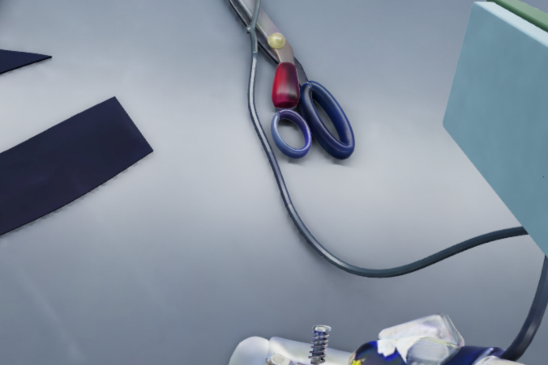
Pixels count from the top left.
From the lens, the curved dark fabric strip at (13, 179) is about 0.419 m away.
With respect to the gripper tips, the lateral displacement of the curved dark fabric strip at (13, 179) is 0.180 m left.
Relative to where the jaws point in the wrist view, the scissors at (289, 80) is 0.171 m down.
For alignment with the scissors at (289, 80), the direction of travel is right.
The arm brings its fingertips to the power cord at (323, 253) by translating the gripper 0.082 m right, 0.286 m down and 0.258 m forward.
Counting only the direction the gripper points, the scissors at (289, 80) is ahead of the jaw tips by 0.385 m.
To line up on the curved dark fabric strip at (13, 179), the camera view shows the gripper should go down.
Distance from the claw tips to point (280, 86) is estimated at 0.421 m.
